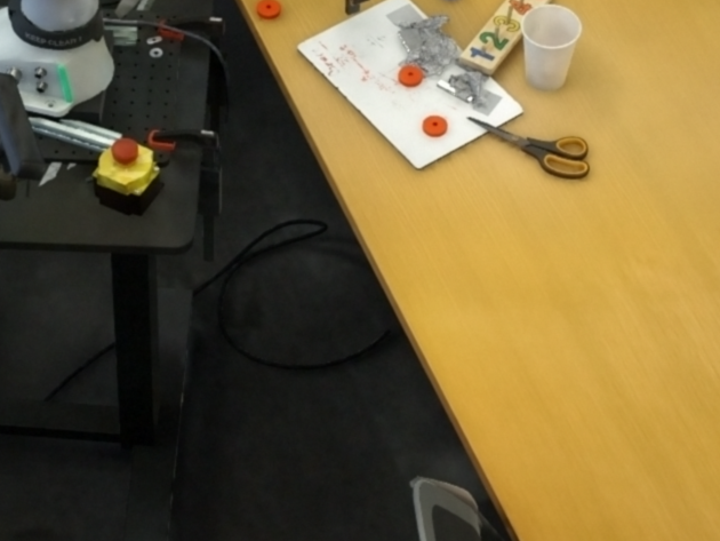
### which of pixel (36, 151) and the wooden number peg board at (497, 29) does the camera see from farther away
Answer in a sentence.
Of pixel (36, 151) and the wooden number peg board at (497, 29), the one with the larger depth is the wooden number peg board at (497, 29).

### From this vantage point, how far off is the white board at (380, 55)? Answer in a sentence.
The distance from the camera to the white board at (380, 55) is 3.71 m.

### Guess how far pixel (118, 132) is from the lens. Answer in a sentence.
Seen from the camera, pixel (118, 132) lies at a depth of 3.66 m.

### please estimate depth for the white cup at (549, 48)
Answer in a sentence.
The distance from the camera to the white cup at (549, 48) is 3.59 m.

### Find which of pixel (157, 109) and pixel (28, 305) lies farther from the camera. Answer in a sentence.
Ranking pixel (157, 109) and pixel (28, 305) by depth, the farther comes out as pixel (28, 305).

